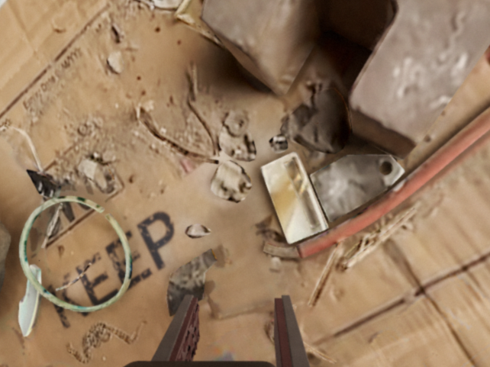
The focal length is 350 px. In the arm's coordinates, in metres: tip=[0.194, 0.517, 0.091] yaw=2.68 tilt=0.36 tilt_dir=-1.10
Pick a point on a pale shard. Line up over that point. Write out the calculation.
Pale shard: at (32, 304)
Going straight down, the gripper lands at: (265, 292)
Error right in the picture ≈ -0.166 m
Error up in the picture ≈ -0.020 m
Picture right, in the arm's axes = (cos(yaw), sin(yaw)) = (cos(2.68), sin(2.68)) = (-0.895, 0.445)
Picture up, in the arm's axes = (-sin(yaw), cos(yaw)) = (-0.445, -0.895)
Move = error right * picture right + error up * picture up = -0.166 * (-0.895, 0.445) + (-0.020) * (-0.445, -0.895) = (0.157, -0.056) m
New position = tip + move = (0.194, 0.517) + (0.157, -0.056) = (0.351, 0.461) m
Distance to move = sqrt(0.157^2 + (-0.056)^2) = 0.167 m
Already lined up (within 0.02 m)? 0.167 >= 0.02, so no
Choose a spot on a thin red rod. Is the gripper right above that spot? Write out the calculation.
Thin red rod: at (450, 149)
Going straight down, the gripper lands at: (265, 292)
Error right in the picture ≈ 0.090 m
Error up in the picture ≈ 0.075 m
Picture right, in the arm's axes = (cos(yaw), sin(yaw)) = (cos(2.68), sin(2.68)) = (-0.895, 0.445)
Picture up, in the arm's axes = (-sin(yaw), cos(yaw)) = (-0.445, -0.895)
Move = error right * picture right + error up * picture up = 0.090 * (-0.895, 0.445) + 0.075 * (-0.445, -0.895) = (-0.114, -0.027) m
New position = tip + move = (0.194, 0.517) + (-0.114, -0.027) = (0.080, 0.490) m
Distance to move = sqrt((-0.114)^2 + (-0.027)^2) = 0.117 m
Lined up (within 0.02 m)? 0.117 >= 0.02, so no
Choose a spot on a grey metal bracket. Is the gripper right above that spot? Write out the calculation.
Grey metal bracket: at (356, 171)
Going straight down, the gripper lands at: (265, 292)
Error right in the picture ≈ 0.049 m
Error up in the picture ≈ 0.066 m
Picture right, in the arm's axes = (cos(yaw), sin(yaw)) = (cos(2.68), sin(2.68)) = (-0.895, 0.445)
Picture up, in the arm's axes = (-sin(yaw), cos(yaw)) = (-0.445, -0.895)
Move = error right * picture right + error up * picture up = 0.049 * (-0.895, 0.445) + 0.066 * (-0.445, -0.895) = (-0.073, -0.037) m
New position = tip + move = (0.194, 0.517) + (-0.073, -0.037) = (0.121, 0.480) m
Distance to move = sqrt((-0.073)^2 + (-0.037)^2) = 0.082 m
Lined up (within 0.02 m)? 0.082 >= 0.02, so no
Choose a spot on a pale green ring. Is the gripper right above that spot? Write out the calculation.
Pale green ring: at (30, 222)
Going straight down, the gripper lands at: (265, 292)
Error right in the picture ≈ -0.150 m
Error up in the picture ≈ 0.038 m
Picture right, in the arm's axes = (cos(yaw), sin(yaw)) = (cos(2.68), sin(2.68)) = (-0.895, 0.445)
Picture up, in the arm's axes = (-sin(yaw), cos(yaw)) = (-0.445, -0.895)
Move = error right * picture right + error up * picture up = -0.150 * (-0.895, 0.445) + 0.038 * (-0.445, -0.895) = (0.117, -0.101) m
New position = tip + move = (0.194, 0.517) + (0.117, -0.101) = (0.311, 0.416) m
Distance to move = sqrt(0.117^2 + (-0.101)^2) = 0.155 m
Lined up (within 0.02 m)? 0.155 >= 0.02, so no
